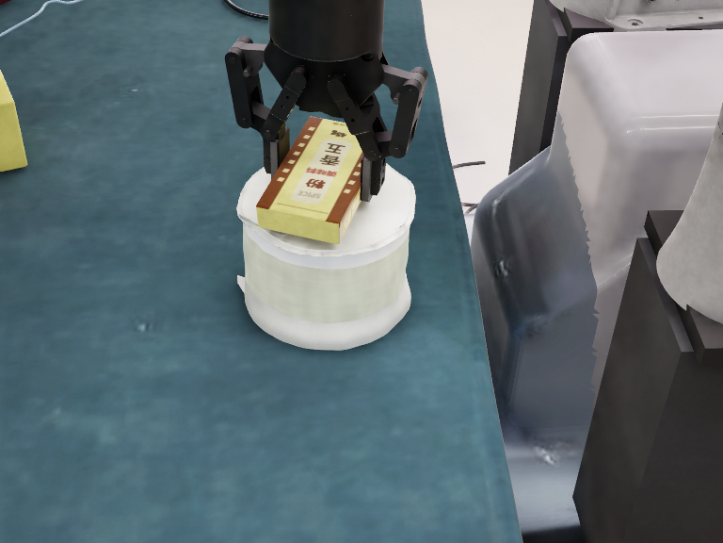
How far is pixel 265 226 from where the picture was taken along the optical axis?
2.518 feet

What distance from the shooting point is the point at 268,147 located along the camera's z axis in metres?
0.790

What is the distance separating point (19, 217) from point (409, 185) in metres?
0.345

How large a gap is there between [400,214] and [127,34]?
52.5cm

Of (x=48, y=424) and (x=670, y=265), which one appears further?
(x=670, y=265)

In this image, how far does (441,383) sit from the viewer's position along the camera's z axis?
80.7 centimetres

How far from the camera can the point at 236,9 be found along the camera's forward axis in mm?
1233

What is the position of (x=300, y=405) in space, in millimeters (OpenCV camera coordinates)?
(-43, 95, 785)

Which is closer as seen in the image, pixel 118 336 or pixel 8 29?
pixel 118 336

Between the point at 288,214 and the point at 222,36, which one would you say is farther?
the point at 222,36

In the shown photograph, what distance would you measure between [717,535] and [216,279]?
0.509m

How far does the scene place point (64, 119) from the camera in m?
1.058

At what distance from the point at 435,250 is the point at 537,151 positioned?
1.497 ft

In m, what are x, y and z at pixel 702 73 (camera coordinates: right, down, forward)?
(0.343, -0.199, 1.109)

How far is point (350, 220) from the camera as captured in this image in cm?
77.5

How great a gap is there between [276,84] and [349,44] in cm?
43.7

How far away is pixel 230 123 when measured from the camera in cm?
106.3

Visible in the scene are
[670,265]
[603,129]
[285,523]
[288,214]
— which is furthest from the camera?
[603,129]

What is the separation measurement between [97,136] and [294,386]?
0.375 metres

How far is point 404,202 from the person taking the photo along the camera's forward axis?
2.665 ft

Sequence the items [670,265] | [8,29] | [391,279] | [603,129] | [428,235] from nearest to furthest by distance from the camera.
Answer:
[391,279] → [670,265] → [428,235] → [603,129] → [8,29]

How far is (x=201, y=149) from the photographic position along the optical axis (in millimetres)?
1027

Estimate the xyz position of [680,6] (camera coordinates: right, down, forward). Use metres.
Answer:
(0.353, -0.294, 1.223)
